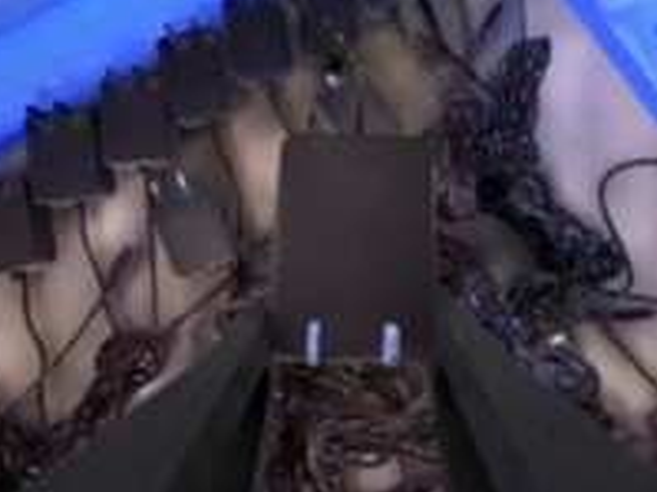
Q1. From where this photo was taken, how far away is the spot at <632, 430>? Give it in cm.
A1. 30.3 cm

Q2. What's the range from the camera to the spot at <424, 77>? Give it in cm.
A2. 29.0 cm

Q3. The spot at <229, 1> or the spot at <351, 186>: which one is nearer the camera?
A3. the spot at <351, 186>

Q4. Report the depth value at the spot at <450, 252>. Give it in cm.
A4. 28.0 cm

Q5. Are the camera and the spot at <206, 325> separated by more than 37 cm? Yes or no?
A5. no

